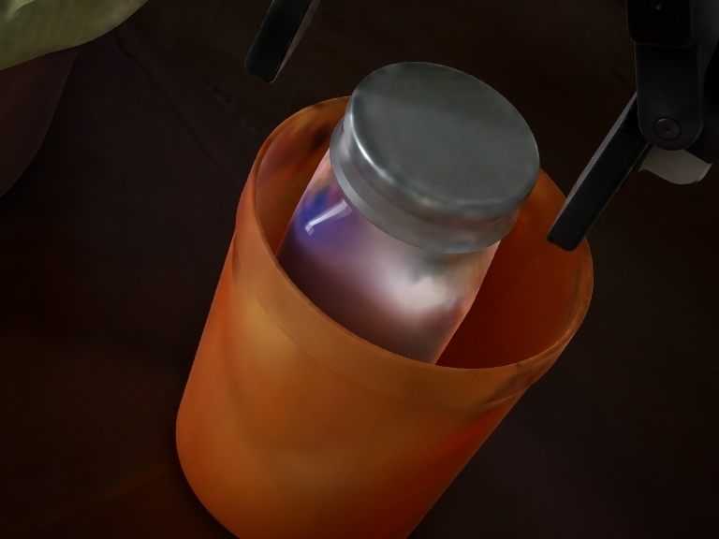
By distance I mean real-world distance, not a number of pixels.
Calculate the distance from the spot at (667, 126) to the spot at (45, 117). Round it. Use a full sentence. Answer: The estimated distance from the spot at (45, 117) to the spot at (667, 126) is 0.17 metres.
Calculate the distance from the spot at (67, 174) to the spot at (443, 399). Round it. Use a full sentence. Answer: The estimated distance from the spot at (443, 399) to the spot at (67, 174) is 0.15 metres.
Calculate the distance from the spot at (82, 371) to the spot at (318, 375). Round it. Use a full sentence. Answer: The estimated distance from the spot at (318, 375) to the spot at (82, 371) is 0.09 metres.
How far is the spot at (318, 375) from me, looking through this camera? Round it. Use a full sentence. Answer: The camera sees the spot at (318, 375) at a depth of 0.52 metres.
